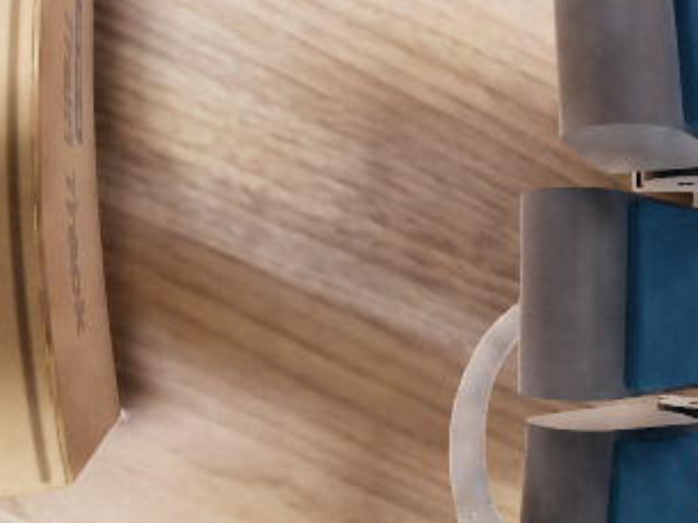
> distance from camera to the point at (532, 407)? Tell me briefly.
About 18.3 centimetres from the camera.
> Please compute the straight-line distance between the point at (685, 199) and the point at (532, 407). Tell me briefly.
~8.1 centimetres
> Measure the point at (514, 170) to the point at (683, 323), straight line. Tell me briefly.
Looks like 11.0 centimetres.
